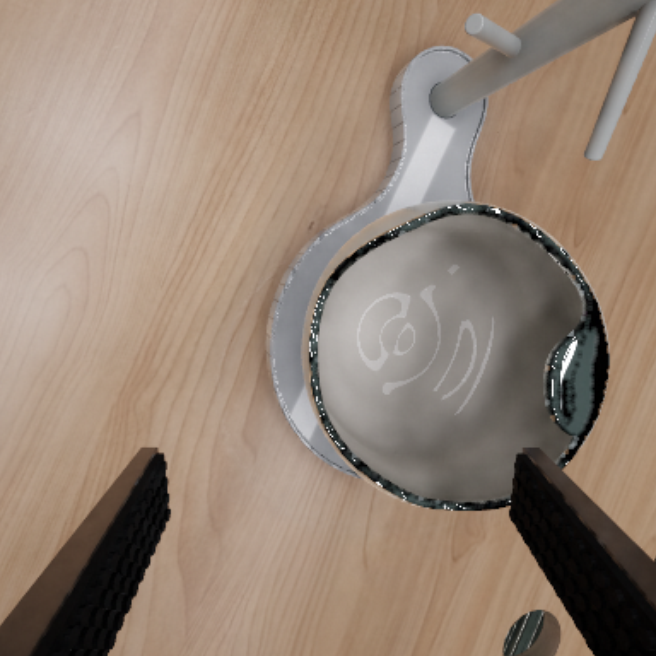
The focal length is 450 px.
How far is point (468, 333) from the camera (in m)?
0.261
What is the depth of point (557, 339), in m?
0.226
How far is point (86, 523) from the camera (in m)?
0.094
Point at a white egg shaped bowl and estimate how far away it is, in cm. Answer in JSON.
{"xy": [434, 292], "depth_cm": 26.0}
